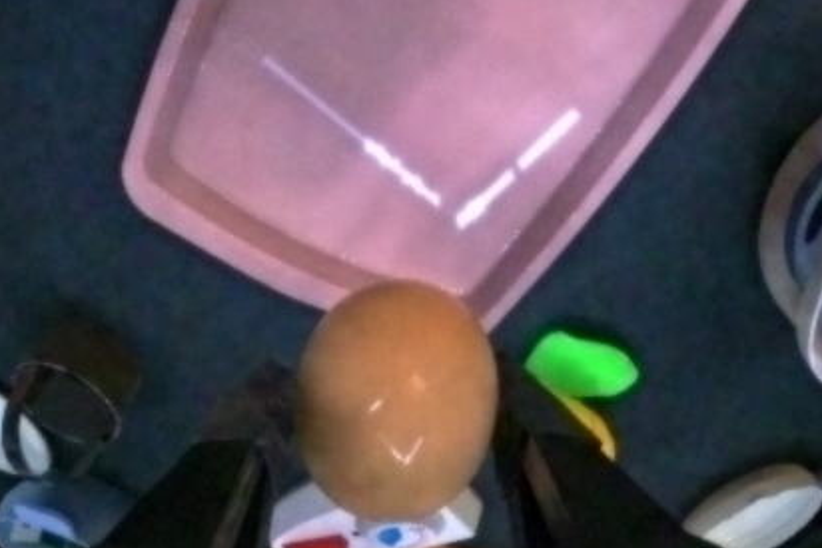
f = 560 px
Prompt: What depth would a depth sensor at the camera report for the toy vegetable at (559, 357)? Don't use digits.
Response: Two hundred twenty-eight millimetres

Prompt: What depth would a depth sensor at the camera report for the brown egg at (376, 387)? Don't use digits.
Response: Ninety millimetres

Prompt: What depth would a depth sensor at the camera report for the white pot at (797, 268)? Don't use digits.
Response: One hundred forty-seven millimetres

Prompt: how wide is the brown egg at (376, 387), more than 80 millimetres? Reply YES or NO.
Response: NO

